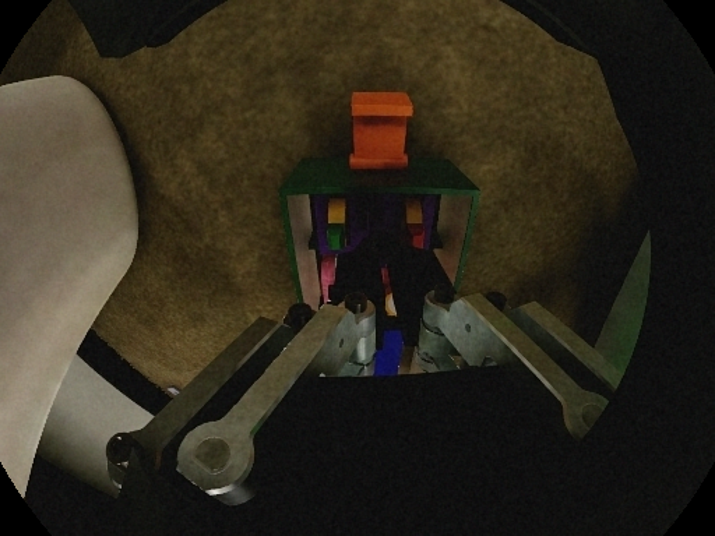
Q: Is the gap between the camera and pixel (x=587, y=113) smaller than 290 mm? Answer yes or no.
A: yes
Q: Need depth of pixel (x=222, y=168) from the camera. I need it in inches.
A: 6.2 in
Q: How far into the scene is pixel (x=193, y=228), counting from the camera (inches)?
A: 7.2 in
